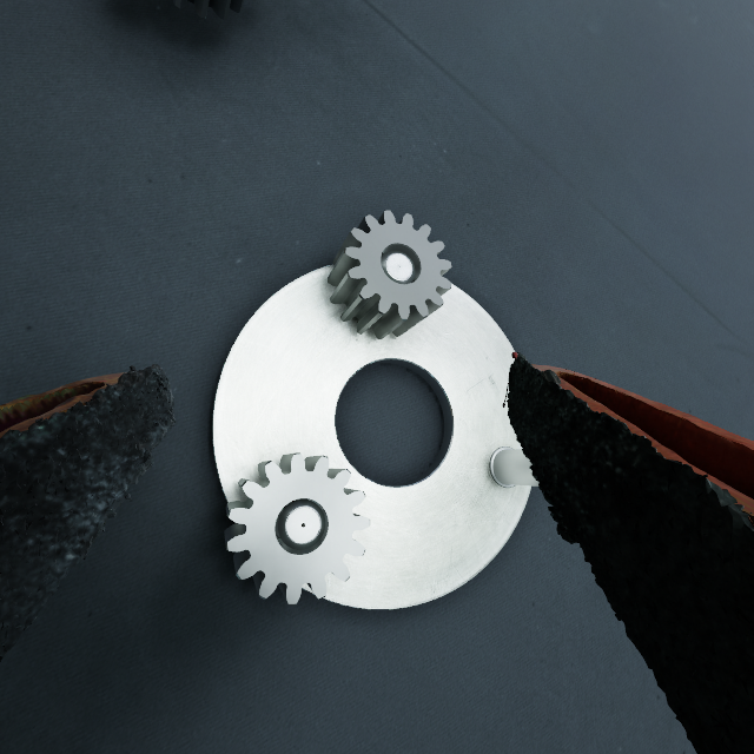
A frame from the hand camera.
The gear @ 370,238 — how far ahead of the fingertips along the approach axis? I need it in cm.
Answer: 8.8 cm or so.
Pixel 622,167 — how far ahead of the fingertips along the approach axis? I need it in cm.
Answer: 22.2 cm or so.
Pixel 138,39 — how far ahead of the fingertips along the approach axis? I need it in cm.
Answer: 13.9 cm or so.
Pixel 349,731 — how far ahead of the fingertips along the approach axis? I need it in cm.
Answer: 2.3 cm or so.
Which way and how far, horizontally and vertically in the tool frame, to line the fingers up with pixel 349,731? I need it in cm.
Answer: To center pixel 349,731 on the tool axis, the gripper moves 0.3 cm to the left and 13.5 cm down.
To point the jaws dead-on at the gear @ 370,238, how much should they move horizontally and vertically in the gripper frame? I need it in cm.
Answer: It's 0.5 cm to the right and 2.5 cm up in the gripper's frame.
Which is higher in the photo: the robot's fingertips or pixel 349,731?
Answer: The robot's fingertips are higher in the photo.
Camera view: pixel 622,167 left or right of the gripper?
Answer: Hmm, right.
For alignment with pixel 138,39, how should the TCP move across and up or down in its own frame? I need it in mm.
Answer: In the gripper's own frame, pointing the fingers straight at pixel 138,39 calls for a shift of 89 mm to the left and 98 mm up.
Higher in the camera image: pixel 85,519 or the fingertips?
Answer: In the camera image, the fingertips appear higher than pixel 85,519.
